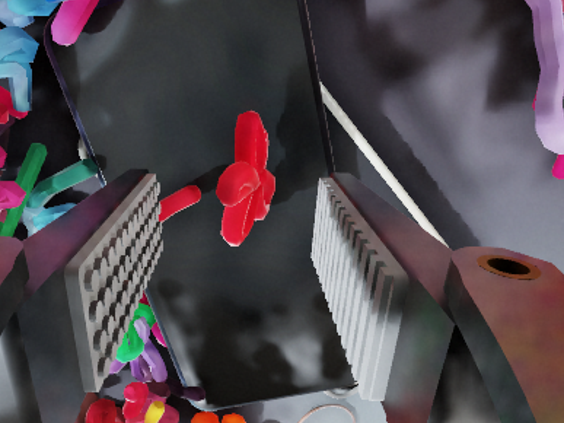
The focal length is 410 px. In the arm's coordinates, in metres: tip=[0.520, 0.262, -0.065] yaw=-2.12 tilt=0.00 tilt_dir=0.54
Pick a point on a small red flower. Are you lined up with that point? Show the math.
Small red flower: at (242, 183)
Where the gripper would land: (238, 199)
Gap right in the picture ≈ 0.000 m
Gap up in the picture ≈ 0.007 m
Picture right, in the arm's axes = (cos(yaw), sin(yaw)) = (cos(-2.12), sin(-2.12)) = (-0.522, -0.853)
Picture up, in the arm's axes = (-sin(yaw), cos(yaw)) = (0.853, -0.522)
Move = gap right × picture right + gap up × picture up = 0.000 × (-0.522, -0.853) + 0.007 × (0.853, -0.522) = (0.006, -0.004) m
Goal = tip + move = (0.520, 0.262) + (0.006, -0.004) = (0.526, 0.258) m
Distance to move = √(0.006² + (-0.004)²) = 0.007 m
Lined up (within 0.02 m)? 0.007 < 0.02, so yes
